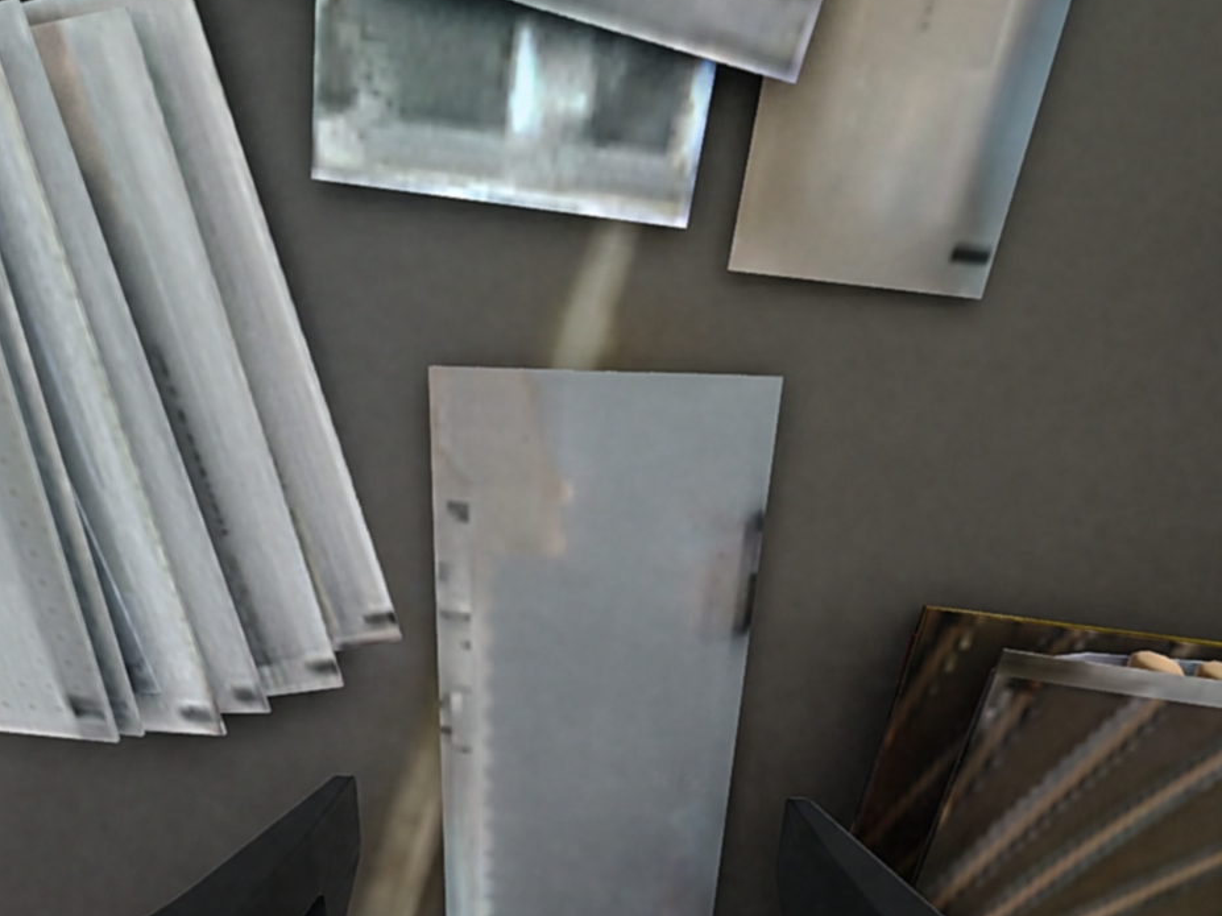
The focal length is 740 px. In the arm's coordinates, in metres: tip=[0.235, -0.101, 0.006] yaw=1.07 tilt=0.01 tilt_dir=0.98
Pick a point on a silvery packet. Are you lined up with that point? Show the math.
Silvery packet: pixel (550, 837)
Going straight down, the gripper lands at: (568, 742)
Error right in the image ≈ -0.003 m
Error up in the image ≈ -0.020 m
Image right, in the arm's axes = (cos(yaw), sin(yaw)) = (cos(1.07), sin(1.07)) = (0.480, 0.877)
Image up, in the arm's axes = (-sin(yaw), cos(yaw)) = (-0.877, 0.480)
Move = error right × image right + error up × image up = -0.003 × (0.480, 0.877) + (-0.020) × (-0.877, 0.480) = (0.016, -0.012) m
Target = tip + move = (0.235, -0.101) + (0.016, -0.012) = (0.251, -0.113) m
Distance to move = √(0.016² + (-0.012)²) = 0.02000 m
Lined up (within 0.02 m)? 0.02000 ≥ 0.02, so no
